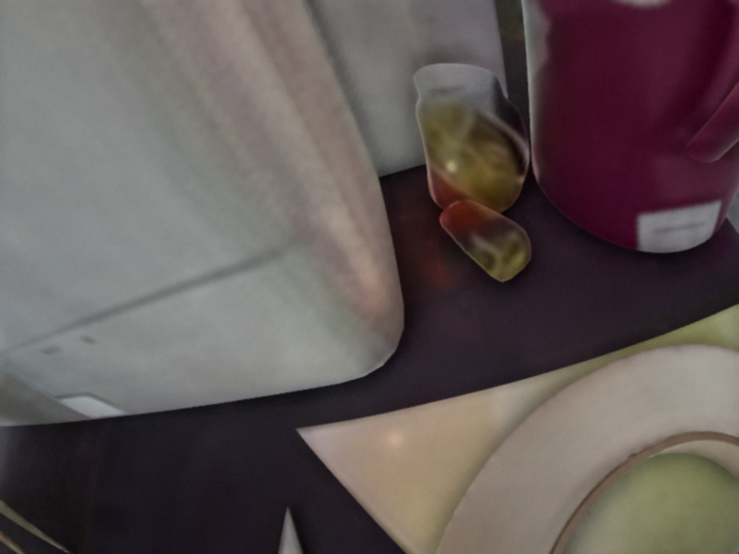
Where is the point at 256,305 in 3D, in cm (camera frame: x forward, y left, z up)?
(8.9, 2.8, -0.7)

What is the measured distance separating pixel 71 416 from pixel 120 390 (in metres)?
0.078

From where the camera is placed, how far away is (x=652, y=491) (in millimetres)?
79

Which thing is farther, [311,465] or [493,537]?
[311,465]

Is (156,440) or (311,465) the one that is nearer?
(311,465)

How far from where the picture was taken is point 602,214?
0.407 feet

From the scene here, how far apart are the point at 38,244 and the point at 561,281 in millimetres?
168

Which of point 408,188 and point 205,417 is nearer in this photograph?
point 205,417

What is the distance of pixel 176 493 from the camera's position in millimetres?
128

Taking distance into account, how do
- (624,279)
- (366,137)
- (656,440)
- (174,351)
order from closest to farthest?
(656,440)
(174,351)
(624,279)
(366,137)

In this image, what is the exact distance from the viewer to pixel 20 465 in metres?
0.162

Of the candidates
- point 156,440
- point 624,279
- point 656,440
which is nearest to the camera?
point 656,440

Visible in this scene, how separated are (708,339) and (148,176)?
0.172m

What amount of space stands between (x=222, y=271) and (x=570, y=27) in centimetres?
11.9

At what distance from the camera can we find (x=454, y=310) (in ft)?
0.467

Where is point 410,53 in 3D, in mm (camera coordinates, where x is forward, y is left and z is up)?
(149, -19, 101)

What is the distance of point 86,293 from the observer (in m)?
0.078

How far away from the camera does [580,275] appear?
13.3 centimetres

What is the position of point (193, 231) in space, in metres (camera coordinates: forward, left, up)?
(0.068, 0.034, 0.009)

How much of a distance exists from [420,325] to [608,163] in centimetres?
9.3

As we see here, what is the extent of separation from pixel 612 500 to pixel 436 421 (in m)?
0.065

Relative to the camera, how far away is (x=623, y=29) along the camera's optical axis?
70mm

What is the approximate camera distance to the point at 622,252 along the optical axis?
0.131m
